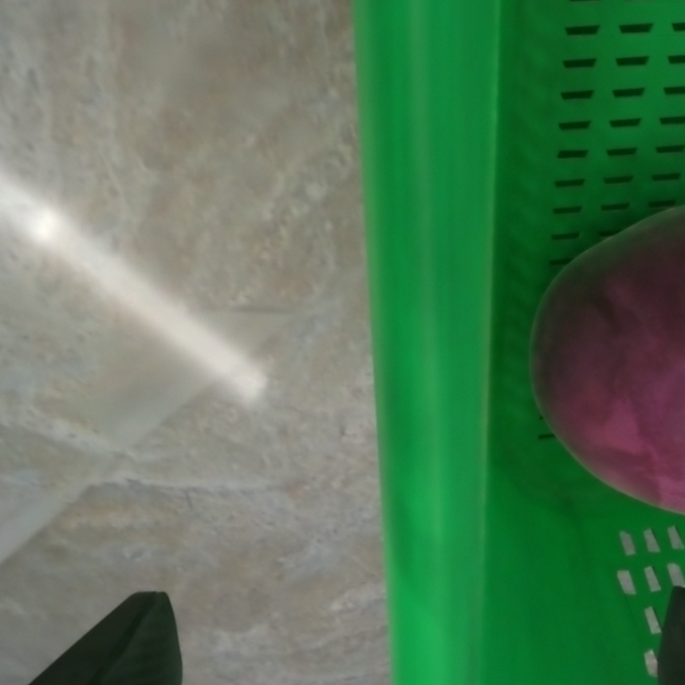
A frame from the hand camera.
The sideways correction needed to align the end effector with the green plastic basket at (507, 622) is sixteen millimetres to the right.
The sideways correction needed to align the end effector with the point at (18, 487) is one hundred twelve millimetres to the left.
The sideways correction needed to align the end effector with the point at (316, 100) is twenty-six millimetres to the left.
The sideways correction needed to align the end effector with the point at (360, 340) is twenty-one millimetres to the left.
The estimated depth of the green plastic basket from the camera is two hundred eleven millimetres.
